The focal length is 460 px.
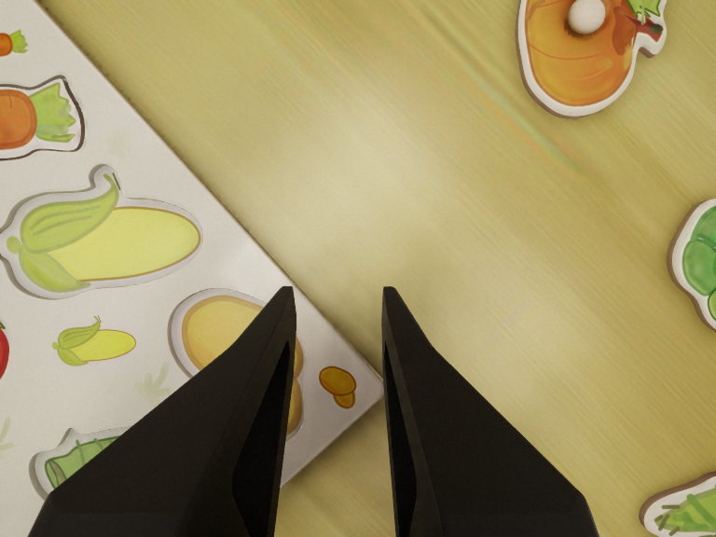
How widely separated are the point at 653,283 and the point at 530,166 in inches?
2.80

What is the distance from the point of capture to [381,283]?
193mm

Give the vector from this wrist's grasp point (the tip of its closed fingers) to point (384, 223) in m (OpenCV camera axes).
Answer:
(0.017, -0.028, 0.062)

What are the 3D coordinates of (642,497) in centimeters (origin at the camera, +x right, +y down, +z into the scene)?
(12.0, 9.7, 19.4)

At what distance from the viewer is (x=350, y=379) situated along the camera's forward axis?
187 millimetres

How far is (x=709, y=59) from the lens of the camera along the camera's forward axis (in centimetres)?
19.0

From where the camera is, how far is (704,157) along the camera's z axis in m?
0.191

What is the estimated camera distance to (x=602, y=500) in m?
0.194

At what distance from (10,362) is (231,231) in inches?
4.13

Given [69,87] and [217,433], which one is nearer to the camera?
[217,433]

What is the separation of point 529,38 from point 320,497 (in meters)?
0.209

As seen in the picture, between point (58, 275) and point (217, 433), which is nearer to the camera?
point (217, 433)

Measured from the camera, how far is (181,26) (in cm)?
19.1

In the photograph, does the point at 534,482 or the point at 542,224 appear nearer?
the point at 534,482

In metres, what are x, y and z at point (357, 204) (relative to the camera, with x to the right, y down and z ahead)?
(0.000, -0.027, 0.192)

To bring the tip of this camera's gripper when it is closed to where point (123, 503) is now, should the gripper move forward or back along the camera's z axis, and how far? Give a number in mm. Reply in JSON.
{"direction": "back", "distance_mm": 73}

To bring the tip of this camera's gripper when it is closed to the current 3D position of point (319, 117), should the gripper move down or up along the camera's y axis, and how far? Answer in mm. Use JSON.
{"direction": "up", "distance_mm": 73}

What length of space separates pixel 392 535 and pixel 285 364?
0.122 meters

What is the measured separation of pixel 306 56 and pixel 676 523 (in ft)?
0.812

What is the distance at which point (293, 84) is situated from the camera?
192 millimetres

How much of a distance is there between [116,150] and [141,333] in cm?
7.4

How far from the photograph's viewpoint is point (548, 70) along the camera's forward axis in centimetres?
18.7

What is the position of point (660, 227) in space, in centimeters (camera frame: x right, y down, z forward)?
(12.6, -1.7, 19.2)

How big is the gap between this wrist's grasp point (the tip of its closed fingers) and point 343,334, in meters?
0.066

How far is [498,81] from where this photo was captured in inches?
7.52
